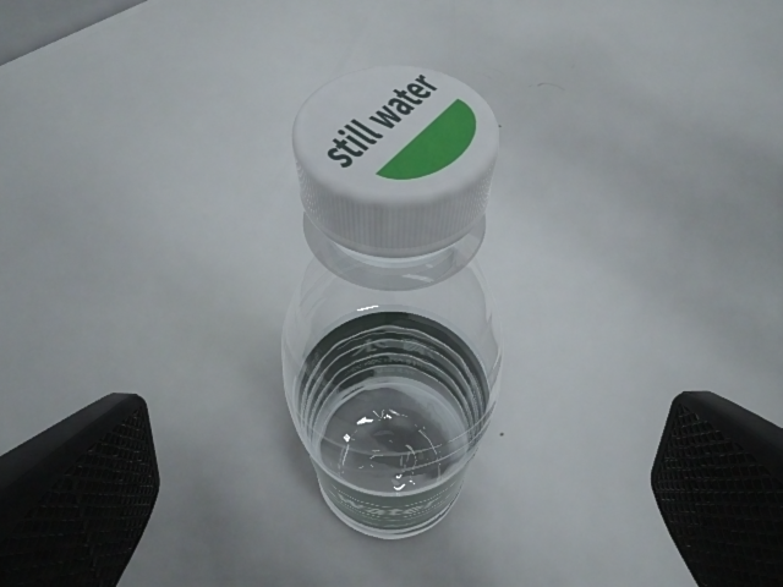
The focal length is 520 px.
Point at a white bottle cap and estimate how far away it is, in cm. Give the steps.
Position in the image: (409, 179)
Edges: (295, 161), (495, 161)
Size in the image = 495 − 295 = 200 px
True size ≈ 2.8 cm
Depth = focal length × true size ÷ size in the image = 520 × 2.8 ÷ 200 = 7.3 cm
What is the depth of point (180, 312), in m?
0.270
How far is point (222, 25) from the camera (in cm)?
42.3
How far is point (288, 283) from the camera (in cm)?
28.0
